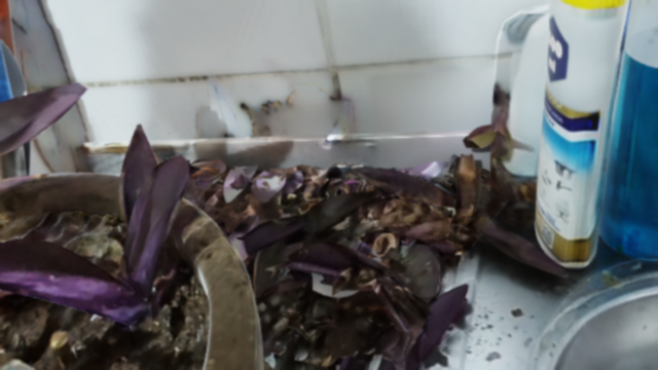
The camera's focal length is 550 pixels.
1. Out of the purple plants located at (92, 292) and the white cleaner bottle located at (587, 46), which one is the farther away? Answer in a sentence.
The white cleaner bottle is farther.
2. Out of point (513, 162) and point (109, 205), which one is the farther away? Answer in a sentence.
Point (513, 162) is farther.
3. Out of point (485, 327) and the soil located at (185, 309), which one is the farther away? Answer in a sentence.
Point (485, 327) is farther.
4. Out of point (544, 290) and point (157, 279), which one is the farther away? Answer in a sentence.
Point (544, 290) is farther.
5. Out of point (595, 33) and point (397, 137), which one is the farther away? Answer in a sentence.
Point (397, 137) is farther.
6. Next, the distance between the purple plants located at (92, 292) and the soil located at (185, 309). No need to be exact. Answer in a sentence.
It comes to 5 cm.
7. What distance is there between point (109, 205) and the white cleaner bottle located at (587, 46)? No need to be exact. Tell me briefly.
~25 cm
